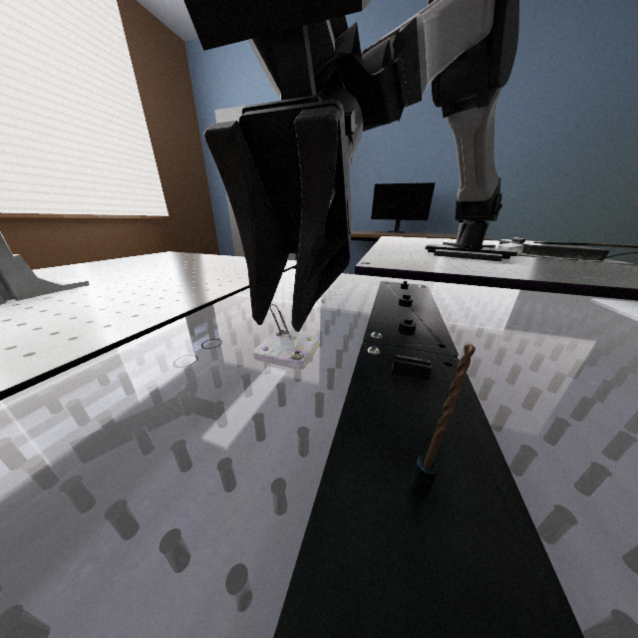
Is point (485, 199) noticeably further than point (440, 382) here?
Yes

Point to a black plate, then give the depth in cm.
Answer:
[391,310], 23.4 cm

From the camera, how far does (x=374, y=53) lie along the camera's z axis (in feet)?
0.61

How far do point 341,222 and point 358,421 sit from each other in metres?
0.13

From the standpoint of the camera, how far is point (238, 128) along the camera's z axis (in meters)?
0.12

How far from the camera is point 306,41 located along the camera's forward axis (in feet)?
0.41

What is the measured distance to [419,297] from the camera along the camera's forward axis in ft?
0.91

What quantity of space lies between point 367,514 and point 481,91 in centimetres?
52.0

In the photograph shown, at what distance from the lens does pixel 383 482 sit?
0.264ft

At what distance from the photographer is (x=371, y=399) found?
11.8 centimetres

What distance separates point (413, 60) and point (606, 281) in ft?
1.47

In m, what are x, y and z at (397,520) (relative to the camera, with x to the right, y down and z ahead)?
(0.025, 0.065, 0.070)

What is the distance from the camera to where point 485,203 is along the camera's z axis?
48.1 centimetres

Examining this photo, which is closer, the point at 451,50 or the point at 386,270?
the point at 451,50

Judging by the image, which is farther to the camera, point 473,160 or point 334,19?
point 473,160

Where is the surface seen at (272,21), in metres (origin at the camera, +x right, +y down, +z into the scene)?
(-0.023, -0.148, 0.109)

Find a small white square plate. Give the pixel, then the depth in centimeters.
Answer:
[302,347], 16.4 centimeters

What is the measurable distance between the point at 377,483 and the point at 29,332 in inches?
11.84

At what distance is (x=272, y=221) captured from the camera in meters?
0.17
